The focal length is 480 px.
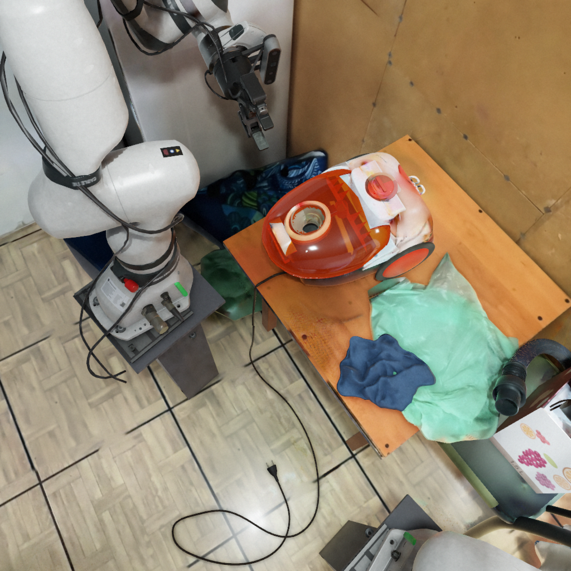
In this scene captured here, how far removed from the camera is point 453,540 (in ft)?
1.774

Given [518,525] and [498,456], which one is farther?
[498,456]

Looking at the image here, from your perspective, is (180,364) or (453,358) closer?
(453,358)

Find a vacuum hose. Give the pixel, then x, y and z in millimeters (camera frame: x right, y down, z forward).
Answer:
(513, 387), at (414, 185, 869)

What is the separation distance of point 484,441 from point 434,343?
326mm

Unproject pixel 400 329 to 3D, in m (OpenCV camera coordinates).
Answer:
(0.247, 0.094, 1.032)

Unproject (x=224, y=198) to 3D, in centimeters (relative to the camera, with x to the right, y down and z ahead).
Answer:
(-22.7, -32.2, 178.0)

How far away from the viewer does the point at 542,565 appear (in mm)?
1004

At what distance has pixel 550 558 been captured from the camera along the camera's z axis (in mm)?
983

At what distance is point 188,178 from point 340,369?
0.509 meters

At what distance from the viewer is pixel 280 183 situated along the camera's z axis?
1.803 meters

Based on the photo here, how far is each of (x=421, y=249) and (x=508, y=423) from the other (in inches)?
18.02

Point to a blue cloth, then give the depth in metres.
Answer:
(371, 364), 0.992 metres

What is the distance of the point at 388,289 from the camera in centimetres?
107.1

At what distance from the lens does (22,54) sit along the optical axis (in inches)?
20.10

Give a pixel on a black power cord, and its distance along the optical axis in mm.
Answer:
[271,469], 1548 mm

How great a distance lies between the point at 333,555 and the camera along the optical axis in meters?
1.275

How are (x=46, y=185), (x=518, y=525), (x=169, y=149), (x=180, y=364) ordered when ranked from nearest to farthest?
(x=46, y=185)
(x=169, y=149)
(x=518, y=525)
(x=180, y=364)

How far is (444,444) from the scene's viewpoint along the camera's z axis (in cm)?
115.7

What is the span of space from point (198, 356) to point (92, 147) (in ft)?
2.800
